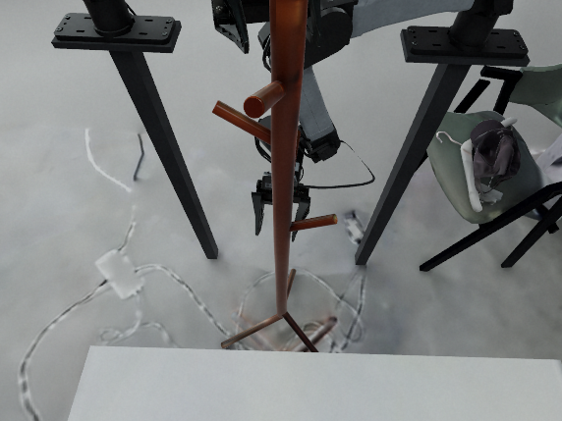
Input: Distance of the brown wooden coat rack at pixel (282, 143) relative to the grey cap at pixel (489, 144)? I need it in m. Round it.
Output: Looks like 1.0 meters.
Input: Distance of the white clothes hanger at pixel (468, 168) relative to the surface at (54, 335)? I need it in m. Round it.
Output: Looks like 1.6 meters.
Input: Distance of the surface at (440, 404) relative to the surface at (495, 111)? I need it in m. Round it.
Output: Looks like 1.1 meters.
Input: Distance of the surface at (47, 187) relative to the surface at (37, 307)? I need it in m. Round it.
Output: Looks like 0.6 meters.
Input: Distance of the surface at (288, 357) relative to the surface at (513, 258)? I need it in m. Round it.
Output: Looks like 1.2 meters.
Input: What's the range from the camera to the white clothes hanger at pixel (468, 168)? I need it in m. Round it.
Output: 1.1 meters from the camera.
Input: Can you tell how much farther the camera is from the grey cap at pixel (489, 144) than from the surface at (440, 404)? I need it in m. Round it.
Output: Roughly 0.6 meters farther from the camera.
